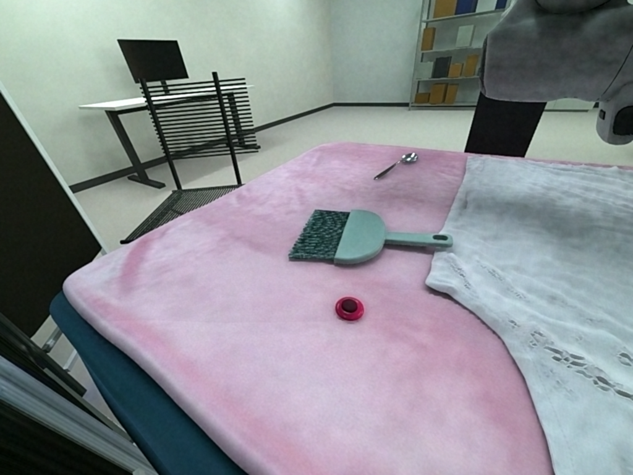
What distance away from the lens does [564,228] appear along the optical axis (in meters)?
0.309

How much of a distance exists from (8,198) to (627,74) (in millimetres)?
1343

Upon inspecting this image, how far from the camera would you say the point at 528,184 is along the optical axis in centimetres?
41.4

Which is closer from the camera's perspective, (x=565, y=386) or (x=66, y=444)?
(x=565, y=386)

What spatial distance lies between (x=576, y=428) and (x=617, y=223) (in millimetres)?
308

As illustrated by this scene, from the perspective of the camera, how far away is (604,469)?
133mm

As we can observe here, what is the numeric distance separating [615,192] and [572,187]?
49 millimetres

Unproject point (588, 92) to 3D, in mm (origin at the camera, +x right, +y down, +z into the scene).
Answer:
(312, -166, 281)

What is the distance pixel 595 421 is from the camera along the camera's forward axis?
0.150 meters

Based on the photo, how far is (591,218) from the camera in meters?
0.320

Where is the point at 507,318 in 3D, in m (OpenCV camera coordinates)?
(0.161, 0.069, 0.207)

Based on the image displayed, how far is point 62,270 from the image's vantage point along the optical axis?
34.55 inches

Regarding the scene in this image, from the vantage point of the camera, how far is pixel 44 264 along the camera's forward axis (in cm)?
81.5

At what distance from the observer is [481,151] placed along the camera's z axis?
0.682 meters

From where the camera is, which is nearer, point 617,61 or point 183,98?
point 617,61

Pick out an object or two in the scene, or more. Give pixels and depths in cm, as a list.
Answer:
- green brush (326,234): 33.4 cm

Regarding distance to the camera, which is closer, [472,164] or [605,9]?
[605,9]

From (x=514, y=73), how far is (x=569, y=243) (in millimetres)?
212
